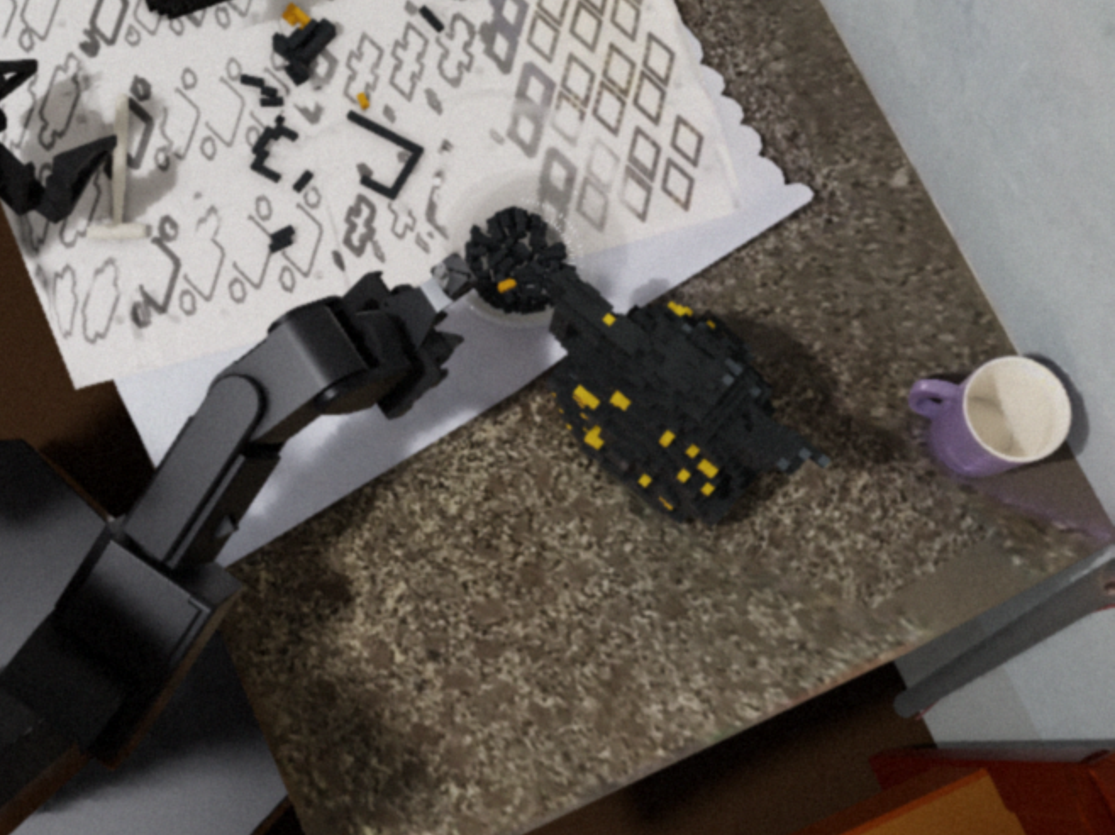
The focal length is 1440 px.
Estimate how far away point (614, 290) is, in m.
1.32
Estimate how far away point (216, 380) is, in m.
1.05
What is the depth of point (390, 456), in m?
1.28
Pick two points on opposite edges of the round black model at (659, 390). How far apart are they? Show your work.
Actual size ≈ 16.9 cm
Endpoints: (579, 447), (738, 336)
Size in pixels = √((738 - 579)² + (447 - 336)²) = 194 px
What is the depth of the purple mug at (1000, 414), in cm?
122.9
